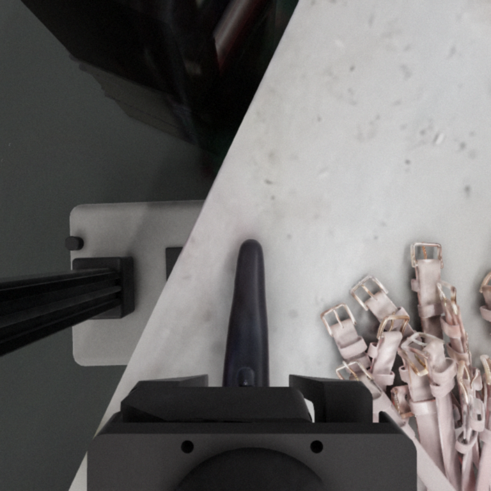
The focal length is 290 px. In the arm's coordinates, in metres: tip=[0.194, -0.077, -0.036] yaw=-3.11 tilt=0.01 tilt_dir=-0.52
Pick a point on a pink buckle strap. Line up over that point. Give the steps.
Pink buckle strap: at (445, 380)
Going straight down, the gripper lands at: (248, 369)
Gap right in the image ≈ 0.149 m
Gap up in the image ≈ -0.010 m
Image right, in the arm's axes = (cos(yaw), sin(yaw)) = (cos(-3.11), sin(-3.11)) = (-1.000, -0.032)
Image up, in the arm's axes = (-sin(yaw), cos(yaw)) = (0.032, -1.000)
Move = gap right × image right + gap up × image up = 0.149 × (-1.000, -0.032) + (-0.010) × (0.032, -1.000) = (-0.149, 0.005) m
New position = tip + move = (0.194, -0.077) + (-0.149, 0.005) = (0.045, -0.072) m
Length of the move = √((-0.149)² + 0.005²) = 0.149 m
Lined up to begin with (within 0.02 m)? 0.149 ≥ 0.02, so no
